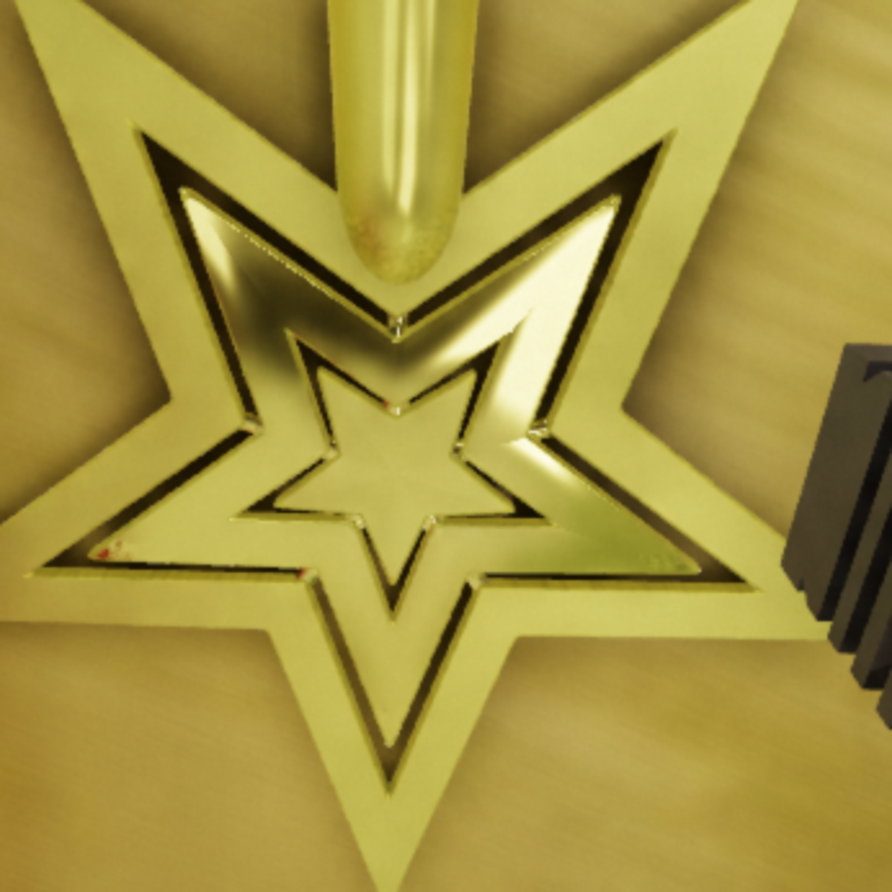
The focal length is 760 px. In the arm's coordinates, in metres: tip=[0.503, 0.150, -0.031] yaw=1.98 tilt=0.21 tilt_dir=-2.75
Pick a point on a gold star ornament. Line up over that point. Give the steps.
Gold star ornament: at (395, 1)
Spot straight below the gripper: (397, 377)
Error right in the image ≈ -0.001 m
Error up in the image ≈ 0.044 m
Image right, in the arm's axes = (cos(yaw), sin(yaw)) = (cos(1.98), sin(1.98)) = (-0.398, 0.917)
Image up, in the arm's axes = (-sin(yaw), cos(yaw)) = (-0.917, -0.398)
Move = error right * image right + error up * image up = -0.001 * (-0.398, 0.917) + 0.044 * (-0.917, -0.398) = (-0.040, -0.018) m
Target = tip + move = (0.503, 0.150) + (-0.040, -0.018) = (0.463, 0.132) m
Length of the move = sqrt((-0.040)^2 + (-0.018)^2) = 0.044 m
Lined up before moving (within 0.02 m)? 0.044 >= 0.02, so no
